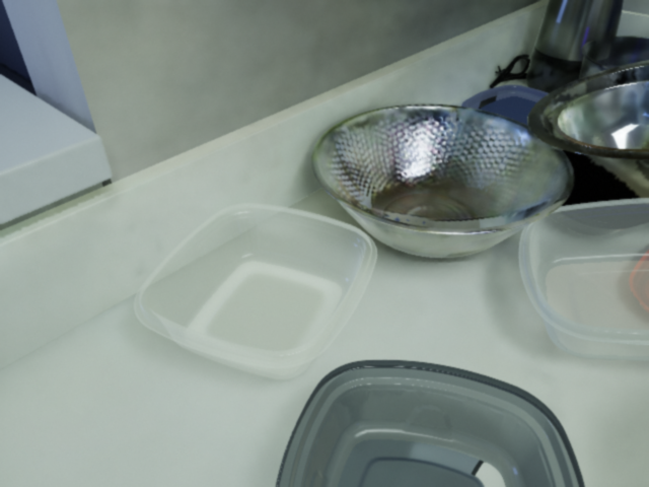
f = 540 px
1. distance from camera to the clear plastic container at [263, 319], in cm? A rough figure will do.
49 cm
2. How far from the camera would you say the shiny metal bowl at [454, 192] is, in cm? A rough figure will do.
64 cm
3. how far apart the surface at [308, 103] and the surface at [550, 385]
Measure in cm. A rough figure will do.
37 cm
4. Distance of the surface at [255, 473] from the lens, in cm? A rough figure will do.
37 cm
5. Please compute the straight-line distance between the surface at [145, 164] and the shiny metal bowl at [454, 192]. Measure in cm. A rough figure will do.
35 cm
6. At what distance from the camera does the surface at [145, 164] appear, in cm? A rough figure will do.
49 cm
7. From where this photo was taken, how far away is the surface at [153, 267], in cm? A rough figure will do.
52 cm
